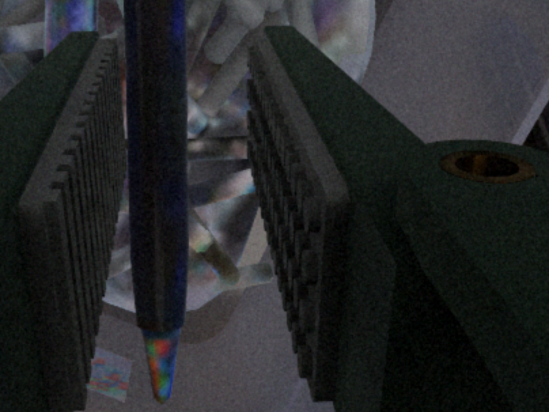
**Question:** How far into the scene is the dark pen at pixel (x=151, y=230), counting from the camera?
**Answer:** approximately 14.1 cm

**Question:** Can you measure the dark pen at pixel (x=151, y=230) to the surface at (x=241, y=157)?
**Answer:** approximately 2.9 cm

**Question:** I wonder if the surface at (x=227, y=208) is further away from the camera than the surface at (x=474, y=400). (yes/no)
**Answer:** yes

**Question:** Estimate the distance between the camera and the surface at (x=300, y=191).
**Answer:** approximately 6.6 cm

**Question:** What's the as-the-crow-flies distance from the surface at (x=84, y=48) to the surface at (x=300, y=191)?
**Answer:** approximately 5.4 cm

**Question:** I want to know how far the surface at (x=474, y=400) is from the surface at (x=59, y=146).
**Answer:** approximately 4.4 cm

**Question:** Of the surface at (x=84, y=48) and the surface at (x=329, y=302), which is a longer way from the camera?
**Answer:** the surface at (x=84, y=48)

